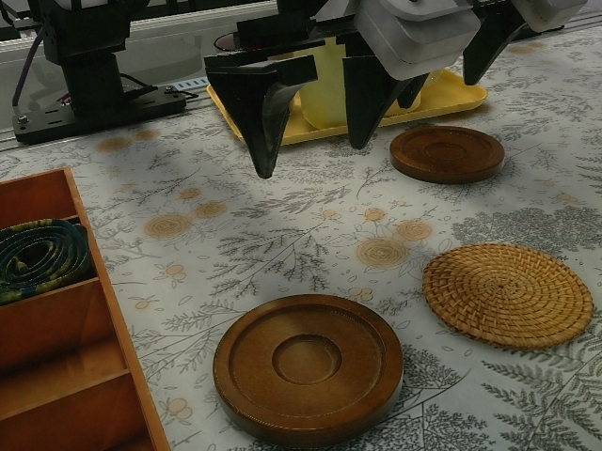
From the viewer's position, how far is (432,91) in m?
0.71

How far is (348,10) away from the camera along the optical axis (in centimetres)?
26.4

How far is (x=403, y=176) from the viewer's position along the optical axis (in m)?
0.54

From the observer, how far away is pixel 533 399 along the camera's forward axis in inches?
12.18

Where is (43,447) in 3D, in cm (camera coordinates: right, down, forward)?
(-12.4, 10.7, 27.2)

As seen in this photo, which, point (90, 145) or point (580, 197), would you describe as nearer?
point (580, 197)

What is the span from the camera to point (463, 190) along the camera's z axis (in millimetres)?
508

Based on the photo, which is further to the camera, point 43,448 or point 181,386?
point 181,386

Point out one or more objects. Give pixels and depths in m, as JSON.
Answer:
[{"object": "brown coaster", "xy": [282, 357], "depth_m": 0.336}]

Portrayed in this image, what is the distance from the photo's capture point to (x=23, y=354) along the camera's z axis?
340 millimetres

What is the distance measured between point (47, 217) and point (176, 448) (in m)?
0.27

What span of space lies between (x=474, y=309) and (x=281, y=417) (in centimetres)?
14.9

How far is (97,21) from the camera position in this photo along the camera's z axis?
23.57 inches

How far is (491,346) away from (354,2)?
0.22 m

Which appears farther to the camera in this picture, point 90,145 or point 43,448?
point 90,145

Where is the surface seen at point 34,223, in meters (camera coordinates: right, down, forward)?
(-0.183, -0.002, 0.388)

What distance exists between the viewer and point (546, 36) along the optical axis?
3.017ft

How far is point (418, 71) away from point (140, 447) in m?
0.23
